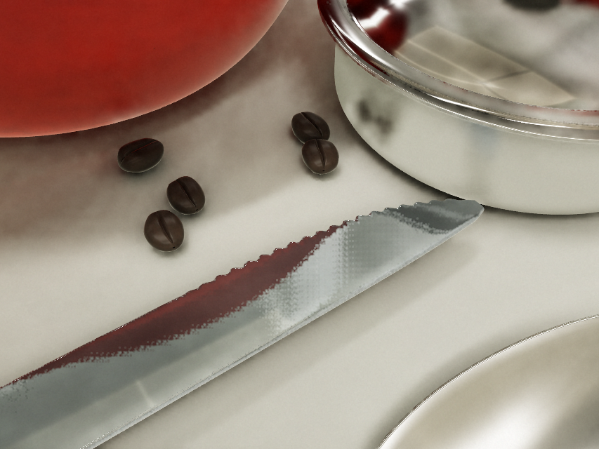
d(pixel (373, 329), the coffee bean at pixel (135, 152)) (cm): 6.5
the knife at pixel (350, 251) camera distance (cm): 11.2
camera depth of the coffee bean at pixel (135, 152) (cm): 14.1
